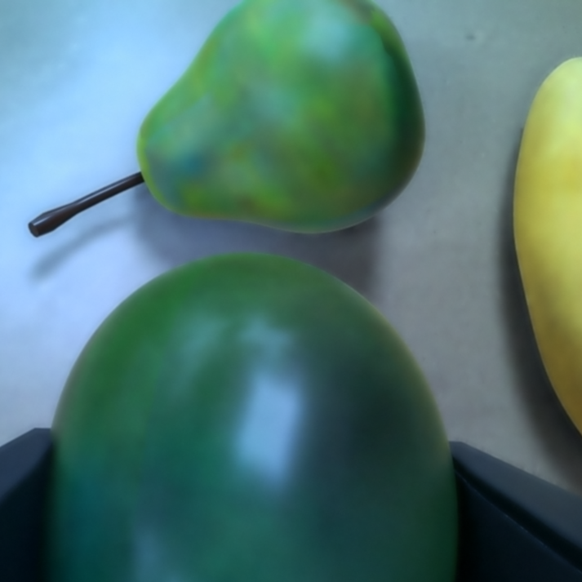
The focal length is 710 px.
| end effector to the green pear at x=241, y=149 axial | 89 millimeters |
